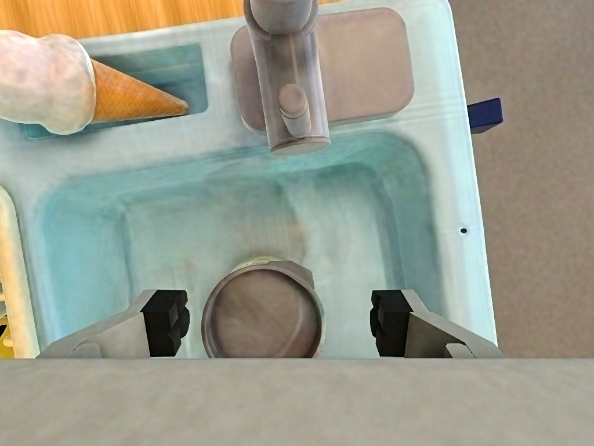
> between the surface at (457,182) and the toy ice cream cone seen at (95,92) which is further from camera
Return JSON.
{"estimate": "surface at (457,182)"}
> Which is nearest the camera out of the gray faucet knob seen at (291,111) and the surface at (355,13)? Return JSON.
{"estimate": "gray faucet knob seen at (291,111)"}
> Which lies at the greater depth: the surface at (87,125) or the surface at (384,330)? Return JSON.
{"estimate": "surface at (87,125)"}
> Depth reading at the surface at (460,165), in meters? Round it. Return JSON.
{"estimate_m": 0.18}
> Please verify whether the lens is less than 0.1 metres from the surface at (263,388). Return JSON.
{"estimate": true}
